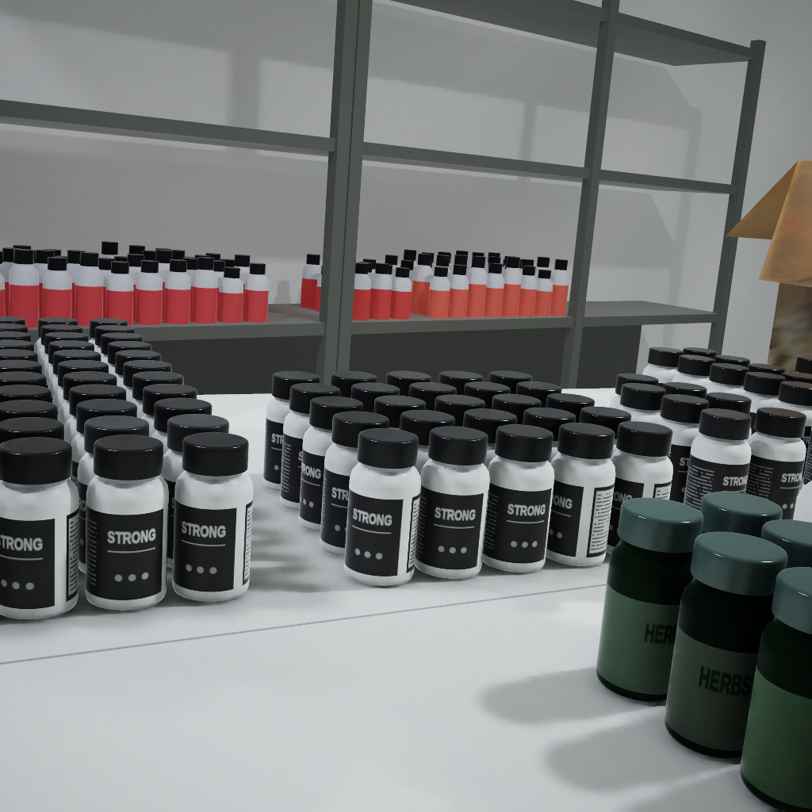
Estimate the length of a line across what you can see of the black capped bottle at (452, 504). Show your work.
Actual span ≈ 10.6 cm
Edge pixels: (448, 577), (458, 426)
Apparent span = √((458 - 448)² + (577 - 426)²) = 151 px
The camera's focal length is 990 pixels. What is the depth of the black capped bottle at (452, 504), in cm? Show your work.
Distance = focal length × actual span / apparent span = 990 × 10.6 / 151 = 69.5 cm
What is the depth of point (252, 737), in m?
0.47
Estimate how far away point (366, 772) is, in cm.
45.3
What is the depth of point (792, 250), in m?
1.58
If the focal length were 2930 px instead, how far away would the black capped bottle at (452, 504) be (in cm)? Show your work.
Distance = focal length × actual span / apparent span = 2930 × 10.6 / 151 = 205.7 cm
